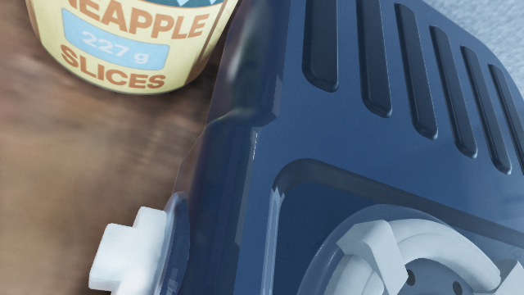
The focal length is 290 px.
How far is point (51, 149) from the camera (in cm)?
8.7
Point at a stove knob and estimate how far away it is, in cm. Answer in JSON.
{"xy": [121, 262], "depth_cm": 5.9}
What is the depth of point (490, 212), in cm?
10.6
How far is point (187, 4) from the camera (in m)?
0.074
